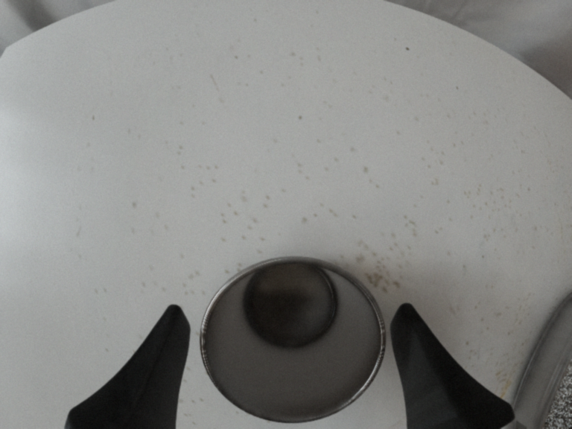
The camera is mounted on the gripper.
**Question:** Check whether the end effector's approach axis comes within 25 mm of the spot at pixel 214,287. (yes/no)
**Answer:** no

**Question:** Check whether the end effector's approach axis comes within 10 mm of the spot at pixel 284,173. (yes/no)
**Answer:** no

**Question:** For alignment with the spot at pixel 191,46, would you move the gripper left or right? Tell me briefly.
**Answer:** Confirmed: left.

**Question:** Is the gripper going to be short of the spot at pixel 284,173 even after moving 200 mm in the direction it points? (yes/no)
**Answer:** no

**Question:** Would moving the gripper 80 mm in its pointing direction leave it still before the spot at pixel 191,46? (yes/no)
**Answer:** yes

